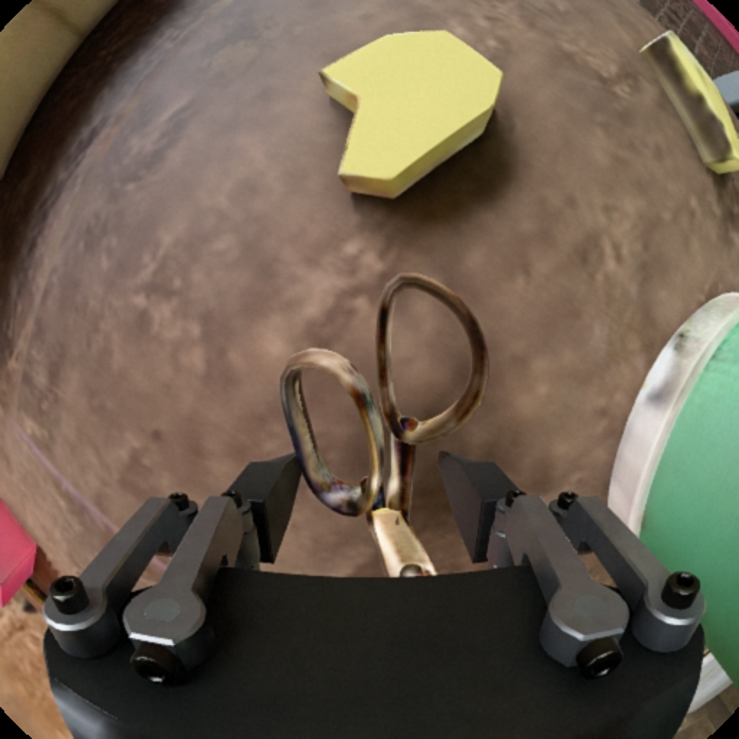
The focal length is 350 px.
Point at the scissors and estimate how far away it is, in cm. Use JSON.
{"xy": [332, 492], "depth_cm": 13.1}
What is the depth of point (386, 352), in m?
0.114
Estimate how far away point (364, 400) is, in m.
0.117
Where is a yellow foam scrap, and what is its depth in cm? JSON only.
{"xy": [387, 91], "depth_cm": 11.3}
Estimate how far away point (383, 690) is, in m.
0.026
